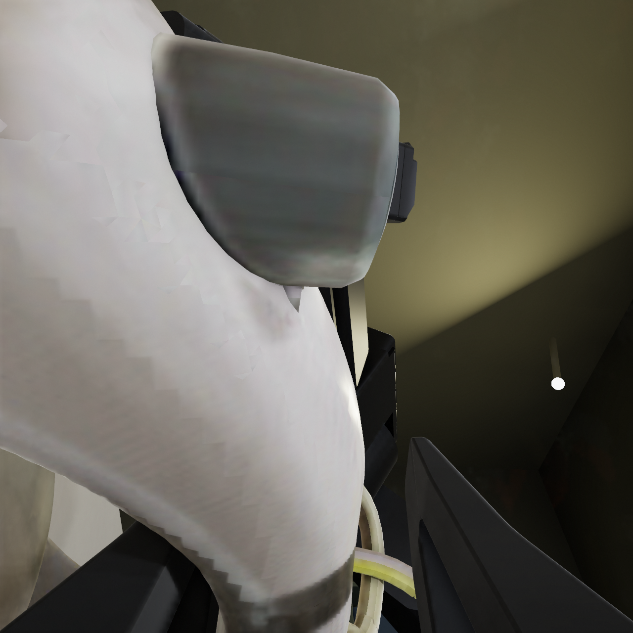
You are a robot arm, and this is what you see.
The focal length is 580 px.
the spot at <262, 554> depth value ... 6 cm.
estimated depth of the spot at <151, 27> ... 4 cm.
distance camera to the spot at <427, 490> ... 9 cm.
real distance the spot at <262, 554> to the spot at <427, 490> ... 4 cm.
